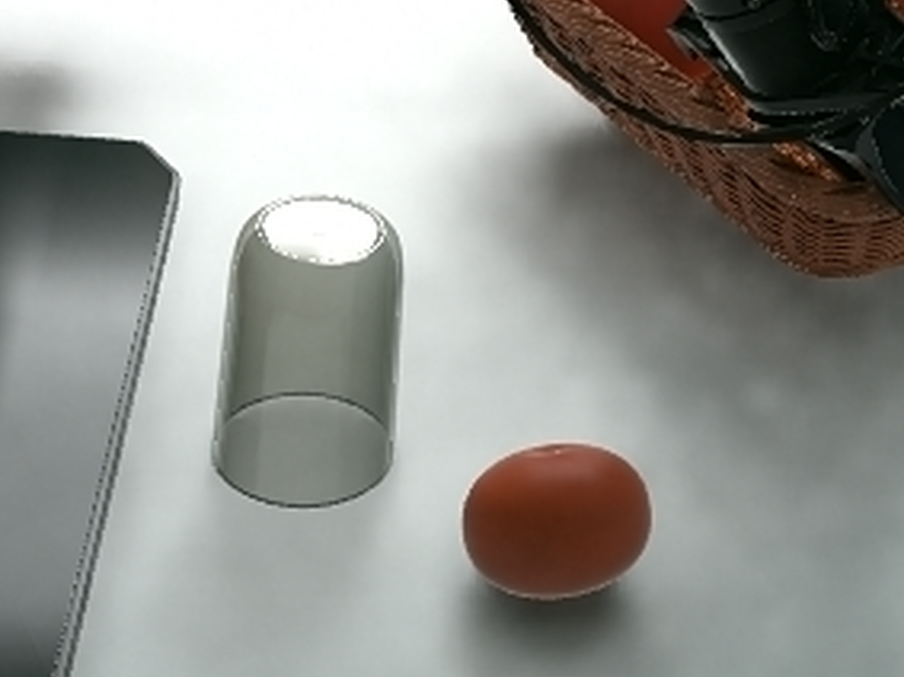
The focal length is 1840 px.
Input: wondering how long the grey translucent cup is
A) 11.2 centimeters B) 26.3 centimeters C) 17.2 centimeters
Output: A
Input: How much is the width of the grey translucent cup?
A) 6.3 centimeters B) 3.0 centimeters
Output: A
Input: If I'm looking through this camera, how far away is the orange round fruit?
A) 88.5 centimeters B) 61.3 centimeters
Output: B
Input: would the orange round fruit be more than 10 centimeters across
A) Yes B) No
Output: B
